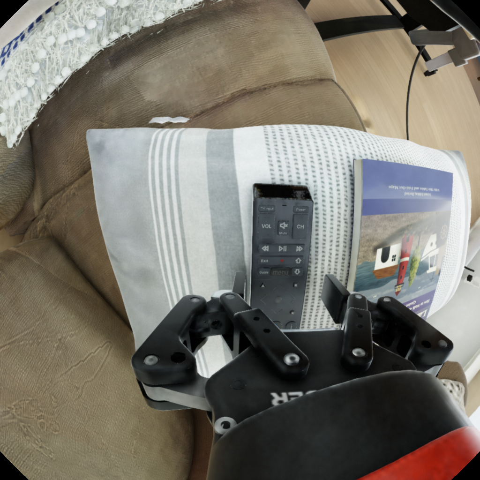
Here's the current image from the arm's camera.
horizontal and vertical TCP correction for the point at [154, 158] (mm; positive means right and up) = [-108, 99]
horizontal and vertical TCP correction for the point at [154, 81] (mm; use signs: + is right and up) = [-170, 245]
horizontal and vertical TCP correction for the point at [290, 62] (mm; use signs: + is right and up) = [40, 283]
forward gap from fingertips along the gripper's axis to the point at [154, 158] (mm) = 22
